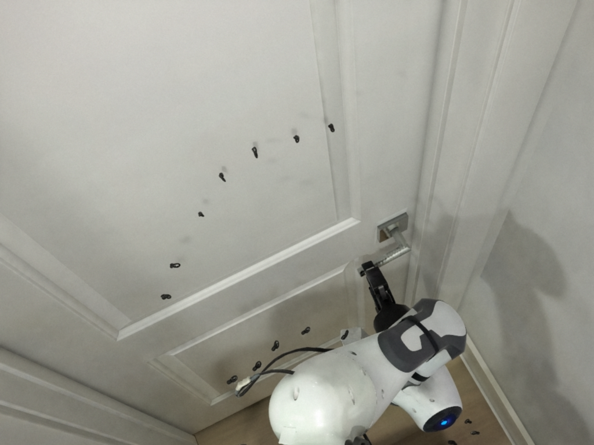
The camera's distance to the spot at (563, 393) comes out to 149.1 cm.
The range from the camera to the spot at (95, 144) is 74.6 cm.
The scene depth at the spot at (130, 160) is 79.8 cm.
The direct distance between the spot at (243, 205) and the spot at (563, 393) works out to 90.9 cm.
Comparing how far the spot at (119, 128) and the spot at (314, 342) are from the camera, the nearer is the spot at (119, 128).
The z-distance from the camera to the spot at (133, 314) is 117.1 cm.
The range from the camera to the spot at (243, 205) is 102.1 cm.
